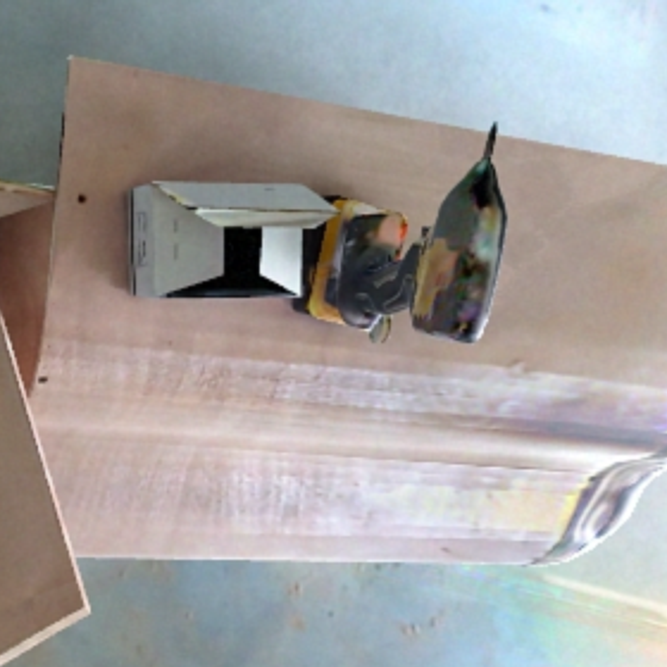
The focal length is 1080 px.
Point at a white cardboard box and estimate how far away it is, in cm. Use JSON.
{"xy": [194, 239], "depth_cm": 86.1}
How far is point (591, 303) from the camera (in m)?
1.112
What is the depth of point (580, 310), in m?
1.109
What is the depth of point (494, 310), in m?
1.073
